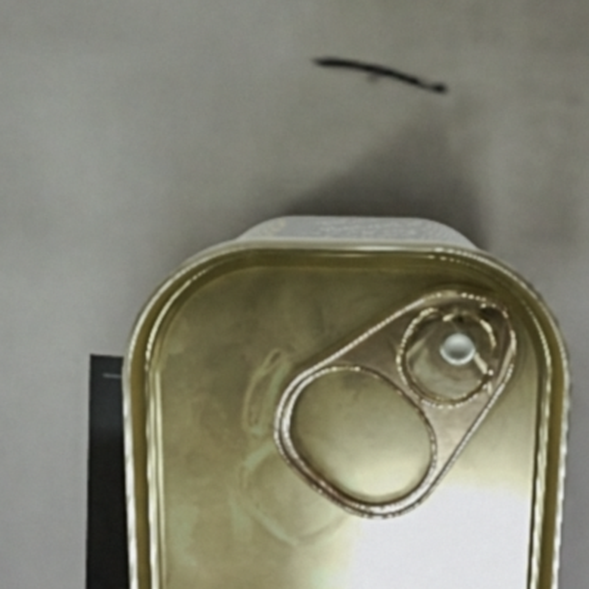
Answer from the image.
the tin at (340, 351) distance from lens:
4.0 inches
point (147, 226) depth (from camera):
5.9 inches
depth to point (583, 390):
5.9 inches
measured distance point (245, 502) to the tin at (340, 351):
1.0 inches
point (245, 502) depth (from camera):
4.2 inches
